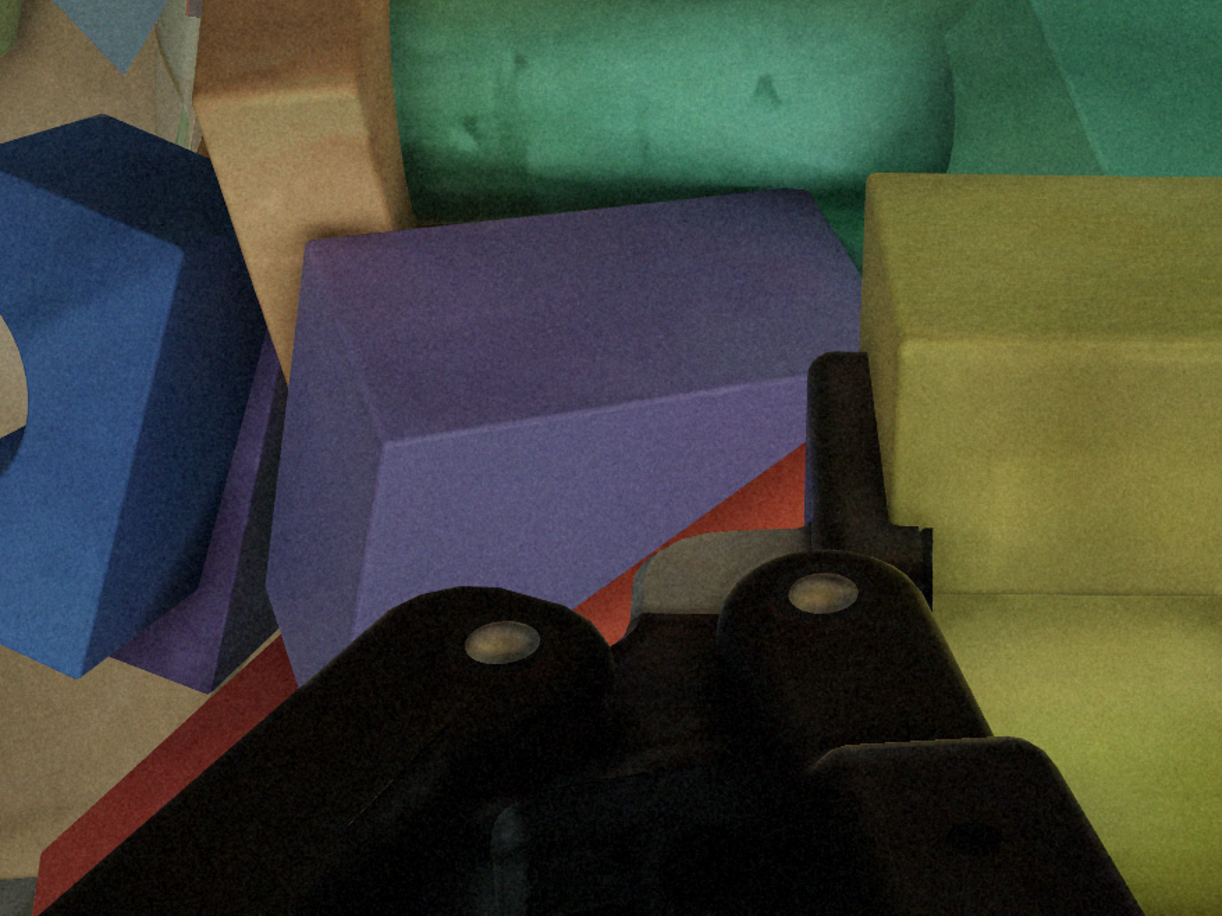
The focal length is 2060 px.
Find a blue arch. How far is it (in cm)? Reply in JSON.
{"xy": [112, 287], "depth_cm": 29.6}
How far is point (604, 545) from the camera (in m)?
0.285
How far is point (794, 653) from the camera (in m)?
0.114
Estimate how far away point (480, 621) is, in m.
0.115
